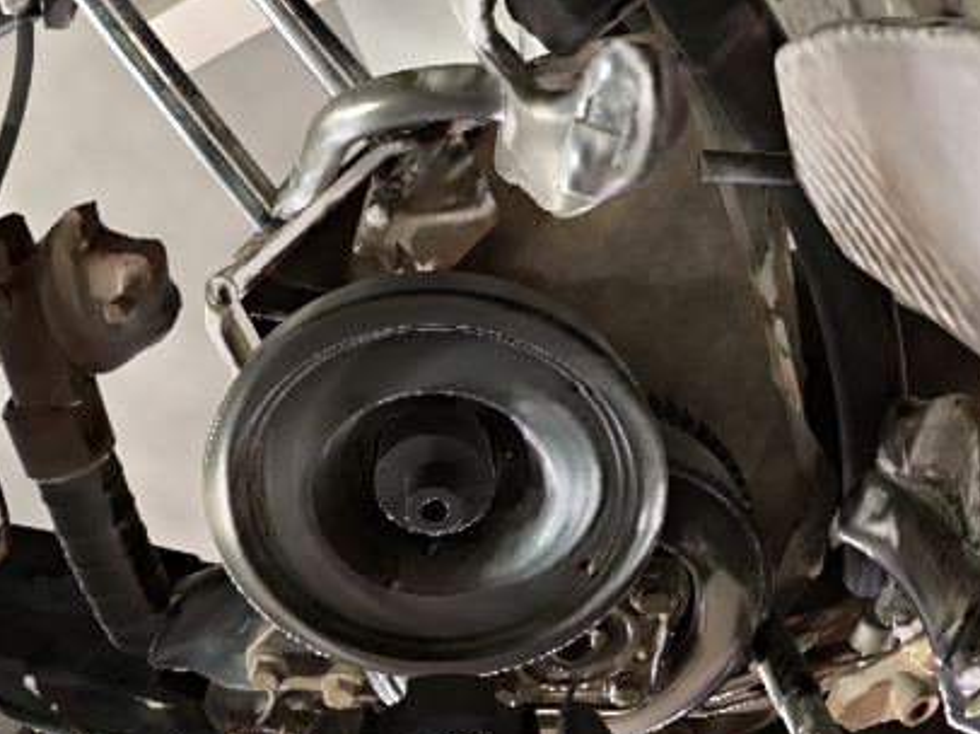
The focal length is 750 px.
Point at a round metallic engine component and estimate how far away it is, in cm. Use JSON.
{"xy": [397, 375], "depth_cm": 15.6}
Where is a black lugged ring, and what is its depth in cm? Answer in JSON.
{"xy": [469, 708], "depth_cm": 8.3}
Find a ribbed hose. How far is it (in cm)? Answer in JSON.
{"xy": [136, 599], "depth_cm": 29.3}
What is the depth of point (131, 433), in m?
1.733
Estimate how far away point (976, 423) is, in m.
0.170
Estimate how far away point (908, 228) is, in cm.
7.5
